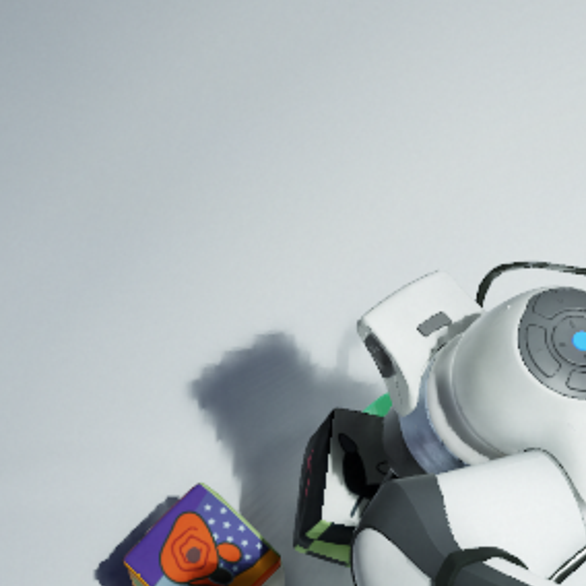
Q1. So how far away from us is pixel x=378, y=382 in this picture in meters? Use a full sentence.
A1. Pixel x=378, y=382 is at a depth of 2.45 m.

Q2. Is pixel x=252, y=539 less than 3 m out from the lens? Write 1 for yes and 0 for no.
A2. 1

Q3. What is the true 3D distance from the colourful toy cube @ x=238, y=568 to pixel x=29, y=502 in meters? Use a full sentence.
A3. distance from the colourful toy cube @ x=238, y=568 to pixel x=29, y=502 is roughly 0.18 m

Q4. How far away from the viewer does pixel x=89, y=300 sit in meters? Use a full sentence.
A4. The range from the camera to pixel x=89, y=300 is 2.48 m.

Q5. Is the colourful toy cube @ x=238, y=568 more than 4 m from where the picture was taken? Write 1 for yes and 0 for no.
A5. 0

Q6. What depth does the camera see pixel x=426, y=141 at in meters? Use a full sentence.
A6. Along the camera's viewing axis, pixel x=426, y=141 is 2.51 m out.

